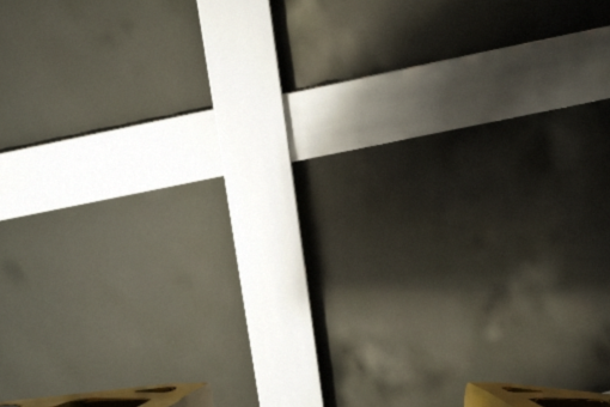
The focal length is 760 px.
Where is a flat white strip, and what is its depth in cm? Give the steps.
Pixel: (254, 53)
Endpoints: (227, 197), (295, 186)
Size in the image = √((295 - 227)² + (197 - 186)²) = 69 px
True size ≈ 1.4 cm
Depth = focal length · true size / size in the image = 760 · 1.4 / 69 = 15.4 cm
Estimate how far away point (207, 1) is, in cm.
14.8
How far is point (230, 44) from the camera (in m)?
0.150
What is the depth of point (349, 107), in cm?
15.4
